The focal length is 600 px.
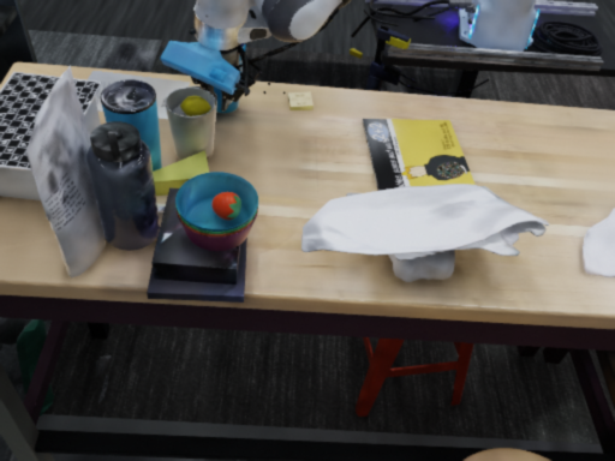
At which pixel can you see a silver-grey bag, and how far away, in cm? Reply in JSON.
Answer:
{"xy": [69, 132], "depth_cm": 83.6}

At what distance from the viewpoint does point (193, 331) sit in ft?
6.759

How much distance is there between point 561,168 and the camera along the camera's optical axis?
122.6 cm

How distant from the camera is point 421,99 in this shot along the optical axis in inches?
53.15

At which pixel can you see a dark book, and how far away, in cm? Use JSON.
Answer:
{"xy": [204, 294], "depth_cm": 90.9}

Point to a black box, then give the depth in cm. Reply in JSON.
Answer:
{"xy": [171, 251], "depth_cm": 90.9}

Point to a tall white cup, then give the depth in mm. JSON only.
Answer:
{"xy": [189, 127], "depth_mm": 1055}

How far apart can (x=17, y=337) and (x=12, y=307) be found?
0.942 metres

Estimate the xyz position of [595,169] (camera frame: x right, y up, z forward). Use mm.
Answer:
(596, 126, 1233)

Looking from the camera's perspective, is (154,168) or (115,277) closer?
(115,277)

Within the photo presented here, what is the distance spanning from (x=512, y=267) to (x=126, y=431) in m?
1.312

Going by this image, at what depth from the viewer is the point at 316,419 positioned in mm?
1878

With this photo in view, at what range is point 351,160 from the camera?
3.878 feet

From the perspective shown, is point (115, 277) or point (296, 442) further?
point (296, 442)

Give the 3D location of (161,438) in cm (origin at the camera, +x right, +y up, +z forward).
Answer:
(-35.0, -50.0, 142.8)

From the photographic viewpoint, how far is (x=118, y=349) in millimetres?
1992

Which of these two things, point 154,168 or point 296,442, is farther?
point 296,442

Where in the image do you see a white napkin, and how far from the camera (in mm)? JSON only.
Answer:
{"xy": [429, 217], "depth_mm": 927}

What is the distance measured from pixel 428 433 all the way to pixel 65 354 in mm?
1205

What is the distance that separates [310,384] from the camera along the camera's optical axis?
77.08 inches

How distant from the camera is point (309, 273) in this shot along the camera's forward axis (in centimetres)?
97.8

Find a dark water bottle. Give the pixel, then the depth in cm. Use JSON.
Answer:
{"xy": [120, 184], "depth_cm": 86.3}

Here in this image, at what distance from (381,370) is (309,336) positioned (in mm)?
403
